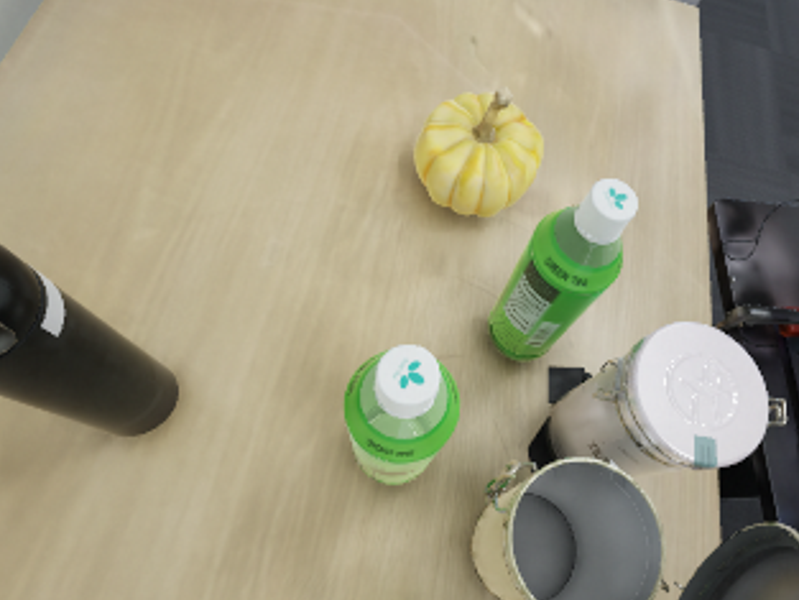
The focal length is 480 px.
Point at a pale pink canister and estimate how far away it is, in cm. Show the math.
Location: (716, 394)
Opposite edges: (646, 334), (661, 472)
Apparent size = √((661 - 646)² + (472 - 334)²) = 139 px
Actual size ≈ 9.0 cm
Depth = focal length · actual size / apparent size = 480 · 9.0 / 139 = 31.1 cm
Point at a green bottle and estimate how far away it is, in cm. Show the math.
Location: (376, 435)
Opposite edges: (345, 417), (458, 417)
Apparent size = 458 - 345 = 113 px
Actual size ≈ 6.2 cm
Depth = focal length · actual size / apparent size = 480 · 6.2 / 113 = 26.3 cm
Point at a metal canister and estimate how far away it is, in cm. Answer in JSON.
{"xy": [585, 560], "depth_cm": 37.9}
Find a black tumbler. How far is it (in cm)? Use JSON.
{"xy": [144, 391], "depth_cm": 34.0}
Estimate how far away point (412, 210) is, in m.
0.498
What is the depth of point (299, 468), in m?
0.396
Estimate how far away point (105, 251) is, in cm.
42.6
